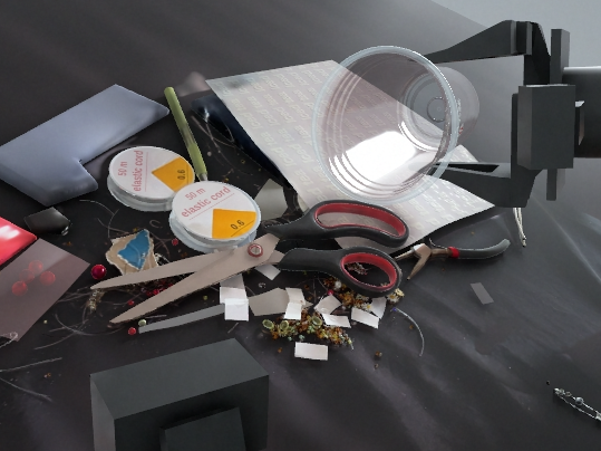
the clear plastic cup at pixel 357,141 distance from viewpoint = 445 millimetres
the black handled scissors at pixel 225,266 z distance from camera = 467 millimetres
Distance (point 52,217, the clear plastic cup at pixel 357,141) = 211 millimetres
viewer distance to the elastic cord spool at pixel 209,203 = 503 millimetres
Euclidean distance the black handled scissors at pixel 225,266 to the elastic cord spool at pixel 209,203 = 59 millimetres
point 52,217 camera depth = 468 millimetres
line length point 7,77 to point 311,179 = 272 millimetres
